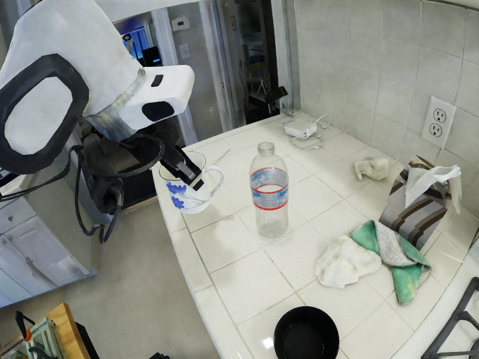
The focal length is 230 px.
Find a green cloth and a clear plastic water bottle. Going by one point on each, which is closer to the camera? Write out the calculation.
Green cloth: pixel (405, 281), depth ≈ 28.8 cm
Clear plastic water bottle: pixel (273, 188), depth ≈ 33.5 cm
Comparison: 28.8 < 33.5
Closer to the camera: green cloth
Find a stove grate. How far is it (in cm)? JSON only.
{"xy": [445, 334], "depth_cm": 20.1}
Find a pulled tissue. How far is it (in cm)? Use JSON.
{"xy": [414, 182], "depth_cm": 28.7}
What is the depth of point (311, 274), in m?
0.357
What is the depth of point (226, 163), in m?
0.651
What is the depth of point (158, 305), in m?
1.200
